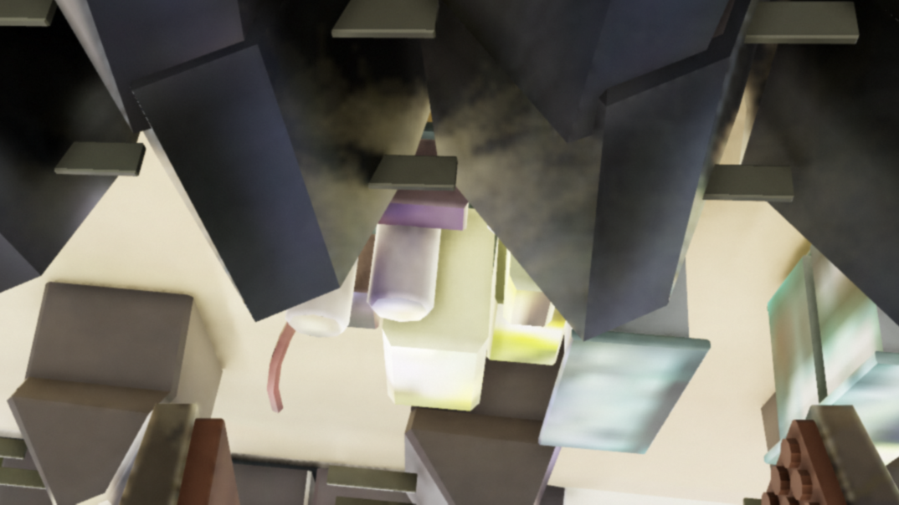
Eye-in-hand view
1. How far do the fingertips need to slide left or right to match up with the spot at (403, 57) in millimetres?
Left 11 millimeters.
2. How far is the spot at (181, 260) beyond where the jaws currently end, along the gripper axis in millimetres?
67 millimeters.
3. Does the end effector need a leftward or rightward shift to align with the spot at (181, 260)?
Left.
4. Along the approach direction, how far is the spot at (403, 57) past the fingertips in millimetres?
7 millimeters.
